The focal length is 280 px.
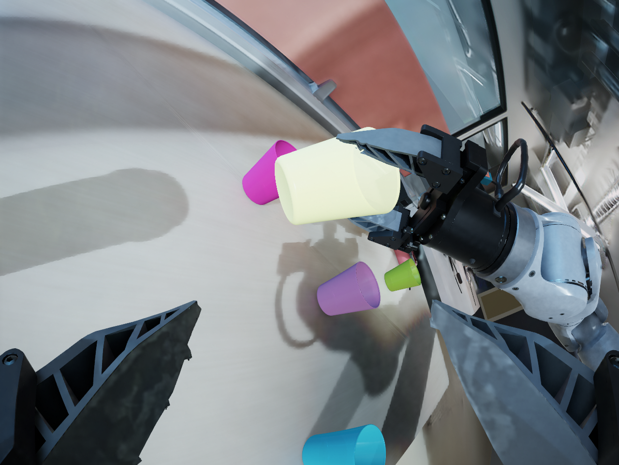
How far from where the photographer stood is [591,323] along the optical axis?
292 mm

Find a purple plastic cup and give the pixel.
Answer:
[335, 292]

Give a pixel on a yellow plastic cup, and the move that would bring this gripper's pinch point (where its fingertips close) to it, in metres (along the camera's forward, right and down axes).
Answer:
[339, 167], offset (0.096, 0.019, -0.077)

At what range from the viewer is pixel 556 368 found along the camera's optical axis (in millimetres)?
42

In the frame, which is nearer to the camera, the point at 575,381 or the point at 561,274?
the point at 575,381

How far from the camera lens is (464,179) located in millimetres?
174

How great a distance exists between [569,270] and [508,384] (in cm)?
23.1

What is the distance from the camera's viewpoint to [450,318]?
0.076 metres

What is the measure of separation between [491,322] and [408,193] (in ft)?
3.416

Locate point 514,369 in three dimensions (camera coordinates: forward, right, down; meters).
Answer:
(0.045, 0.045, 0.030)

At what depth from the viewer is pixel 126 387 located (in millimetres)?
47

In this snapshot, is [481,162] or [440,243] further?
[440,243]

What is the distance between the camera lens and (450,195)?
7.57 inches

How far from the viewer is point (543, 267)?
0.196 m

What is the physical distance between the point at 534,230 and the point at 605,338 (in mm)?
372

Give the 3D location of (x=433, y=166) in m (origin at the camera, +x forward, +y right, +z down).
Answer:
(0.165, 0.080, -0.042)

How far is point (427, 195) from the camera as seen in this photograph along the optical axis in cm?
21.9

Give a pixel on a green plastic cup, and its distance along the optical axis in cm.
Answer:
(406, 272), 67.0 cm

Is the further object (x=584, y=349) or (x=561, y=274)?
(x=584, y=349)

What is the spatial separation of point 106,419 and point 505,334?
0.099 metres
